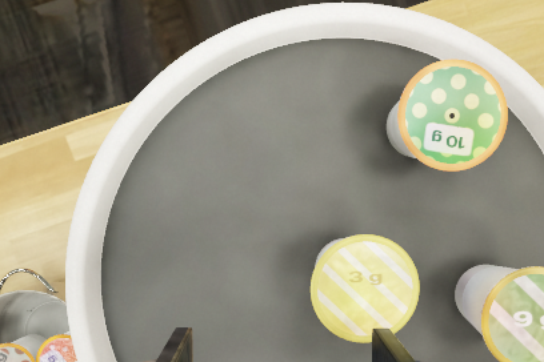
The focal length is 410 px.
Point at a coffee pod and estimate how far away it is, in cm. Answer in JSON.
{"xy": [382, 269], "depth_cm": 18.8}
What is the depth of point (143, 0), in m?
1.127
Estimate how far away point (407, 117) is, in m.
0.186
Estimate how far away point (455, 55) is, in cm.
22.2
